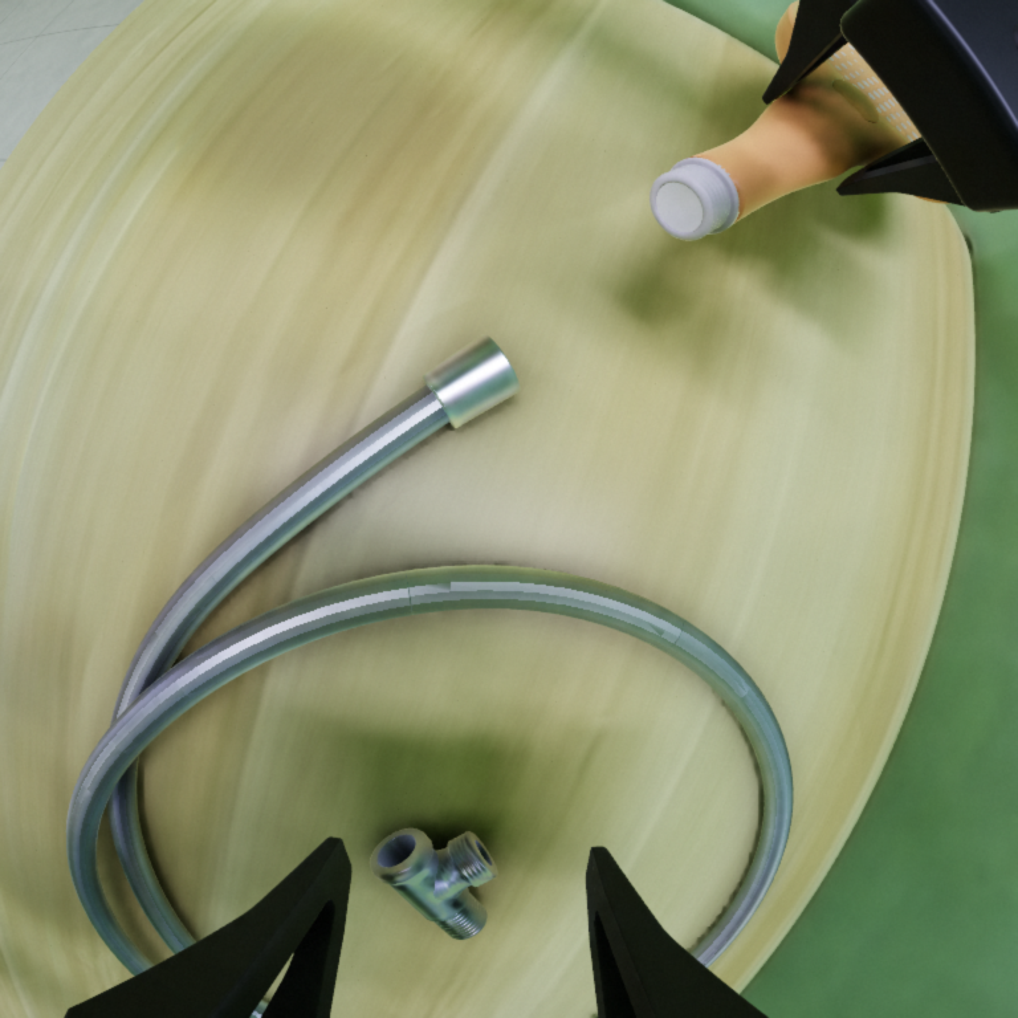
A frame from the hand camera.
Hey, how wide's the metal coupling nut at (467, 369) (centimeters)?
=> Around 2.5 centimeters across.
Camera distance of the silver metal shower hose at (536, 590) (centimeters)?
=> The camera is 16.4 centimeters from the silver metal shower hose at (536, 590).
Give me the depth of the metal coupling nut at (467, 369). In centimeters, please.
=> 15.3 centimeters.
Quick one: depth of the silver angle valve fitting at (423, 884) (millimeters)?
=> Roughly 149 millimeters from the viewpoint.
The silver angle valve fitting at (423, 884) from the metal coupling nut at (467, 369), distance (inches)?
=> About 7.2 inches, straight-line.
